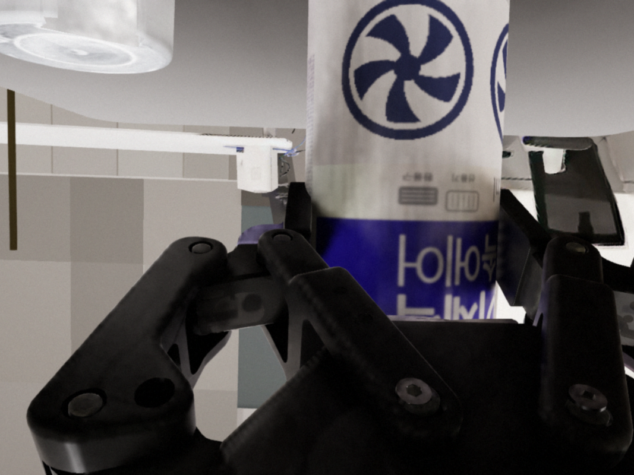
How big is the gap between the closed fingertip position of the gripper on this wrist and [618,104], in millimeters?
396

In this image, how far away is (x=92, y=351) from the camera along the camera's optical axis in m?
0.082

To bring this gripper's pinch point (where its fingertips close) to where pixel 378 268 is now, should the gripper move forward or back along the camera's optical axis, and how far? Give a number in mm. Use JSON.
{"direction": "back", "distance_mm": 38}

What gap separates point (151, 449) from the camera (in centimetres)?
7.3

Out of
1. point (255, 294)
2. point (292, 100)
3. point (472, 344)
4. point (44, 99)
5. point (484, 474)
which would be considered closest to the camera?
point (484, 474)

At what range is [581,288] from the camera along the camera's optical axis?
9.7 cm

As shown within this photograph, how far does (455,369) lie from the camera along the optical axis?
85 millimetres

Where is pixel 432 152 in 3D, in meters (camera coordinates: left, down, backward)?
(-0.030, -0.022, -0.128)

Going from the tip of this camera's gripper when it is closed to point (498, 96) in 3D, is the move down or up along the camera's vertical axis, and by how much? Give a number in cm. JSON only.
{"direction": "up", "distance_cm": 2.8}

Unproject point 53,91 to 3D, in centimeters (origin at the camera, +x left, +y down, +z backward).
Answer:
(25.4, -14.2, -47.1)

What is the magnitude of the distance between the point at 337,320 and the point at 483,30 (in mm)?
91

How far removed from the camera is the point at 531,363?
8.7 cm

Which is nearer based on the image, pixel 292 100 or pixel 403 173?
pixel 403 173

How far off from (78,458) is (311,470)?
0.033m

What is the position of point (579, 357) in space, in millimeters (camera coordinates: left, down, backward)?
(-42, 19, -81)

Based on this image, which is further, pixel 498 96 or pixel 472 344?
pixel 498 96

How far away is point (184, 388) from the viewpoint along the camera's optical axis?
7.6cm

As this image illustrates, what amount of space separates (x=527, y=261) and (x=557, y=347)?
0.052 meters

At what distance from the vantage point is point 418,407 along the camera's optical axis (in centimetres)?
6.9

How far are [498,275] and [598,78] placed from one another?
293 millimetres

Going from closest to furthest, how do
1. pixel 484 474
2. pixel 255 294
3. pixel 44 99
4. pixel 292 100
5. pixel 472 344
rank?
pixel 484 474
pixel 472 344
pixel 255 294
pixel 292 100
pixel 44 99

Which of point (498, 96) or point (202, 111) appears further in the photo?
point (202, 111)

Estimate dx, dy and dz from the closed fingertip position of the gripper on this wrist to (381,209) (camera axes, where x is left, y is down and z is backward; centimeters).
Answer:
(0.9, 0.4, 3.9)

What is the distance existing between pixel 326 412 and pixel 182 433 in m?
0.022

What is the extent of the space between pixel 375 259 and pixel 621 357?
0.062 meters

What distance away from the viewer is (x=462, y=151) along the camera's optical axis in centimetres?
13.0

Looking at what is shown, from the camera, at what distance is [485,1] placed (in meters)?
0.129
